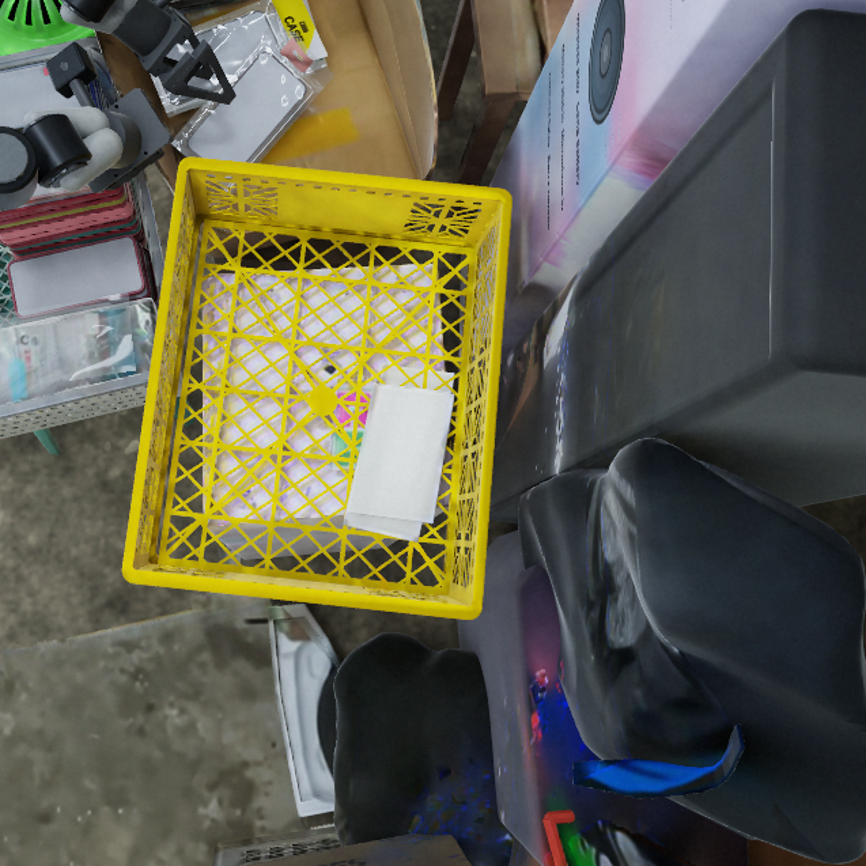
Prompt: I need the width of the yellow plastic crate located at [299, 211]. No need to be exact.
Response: Around 0.32m.

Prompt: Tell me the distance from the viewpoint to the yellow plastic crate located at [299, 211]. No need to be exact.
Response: Around 1.17m.

